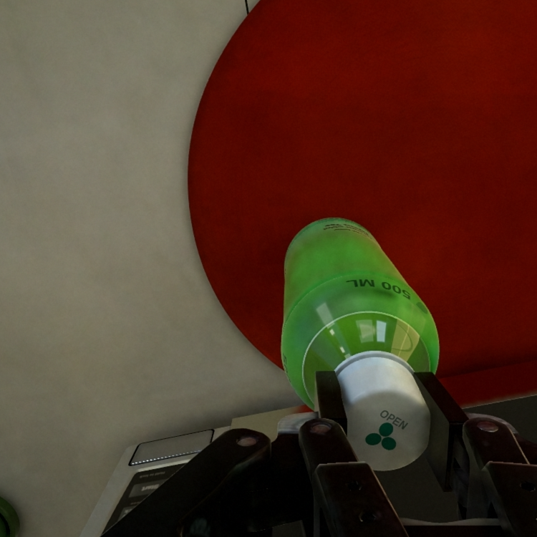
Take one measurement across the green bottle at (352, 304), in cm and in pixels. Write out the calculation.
True span ≈ 5.4 cm
Edge pixels: (282, 325), (411, 287)
Span in pixels = √((411 - 282)² + (325 - 287)²) = 134 px
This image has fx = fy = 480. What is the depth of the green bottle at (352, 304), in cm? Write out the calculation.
Distance from the camera = focal length × true span / span in pixels = 480 × 5.4 / 134 = 19.3 cm
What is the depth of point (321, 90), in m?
0.34
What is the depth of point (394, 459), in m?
0.15
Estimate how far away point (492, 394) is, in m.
0.34
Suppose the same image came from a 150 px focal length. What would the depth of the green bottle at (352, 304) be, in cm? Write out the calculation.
Distance from the camera = focal length × true span / span in pixels = 150 × 5.4 / 134 = 6.0 cm
